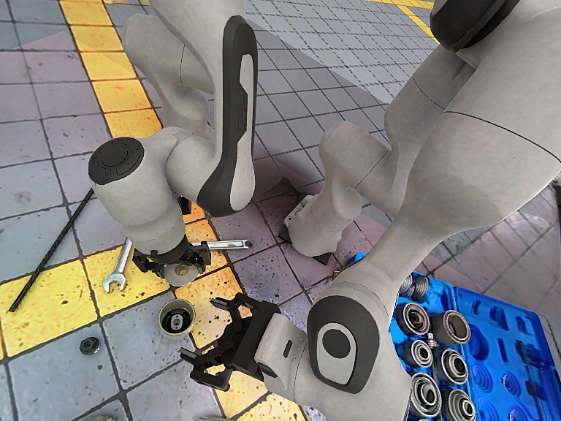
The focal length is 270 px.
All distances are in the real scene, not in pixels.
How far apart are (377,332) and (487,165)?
7.84 inches

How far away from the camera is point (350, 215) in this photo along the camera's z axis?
66.2 cm

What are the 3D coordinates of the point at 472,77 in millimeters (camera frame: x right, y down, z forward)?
(177, -122, 252)

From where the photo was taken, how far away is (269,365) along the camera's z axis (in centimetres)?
33.4

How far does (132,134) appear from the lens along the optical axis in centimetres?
85.4

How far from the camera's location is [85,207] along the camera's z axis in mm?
698

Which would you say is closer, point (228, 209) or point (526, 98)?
point (526, 98)

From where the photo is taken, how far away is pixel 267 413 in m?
0.600

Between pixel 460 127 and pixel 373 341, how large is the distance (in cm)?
23.1

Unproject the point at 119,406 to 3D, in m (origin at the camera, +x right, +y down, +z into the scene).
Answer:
(-0.311, 0.379, 0.530)

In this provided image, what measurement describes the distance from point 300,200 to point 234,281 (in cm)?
34.8

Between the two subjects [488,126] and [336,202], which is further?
[336,202]

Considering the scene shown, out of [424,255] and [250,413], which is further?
[250,413]

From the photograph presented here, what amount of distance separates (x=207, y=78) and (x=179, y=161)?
27.1 centimetres

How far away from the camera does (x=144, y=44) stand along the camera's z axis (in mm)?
530

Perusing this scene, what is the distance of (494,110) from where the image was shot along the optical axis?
22.2cm

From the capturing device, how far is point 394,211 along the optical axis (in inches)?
22.06

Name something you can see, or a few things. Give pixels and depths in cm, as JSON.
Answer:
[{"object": "metal sleeve", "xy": [167, 335], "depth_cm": 52.4}, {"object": "black rod", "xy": [36, 275], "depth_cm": 58.6}, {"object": "black hex fitting", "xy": [92, 340], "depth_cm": 53.8}]
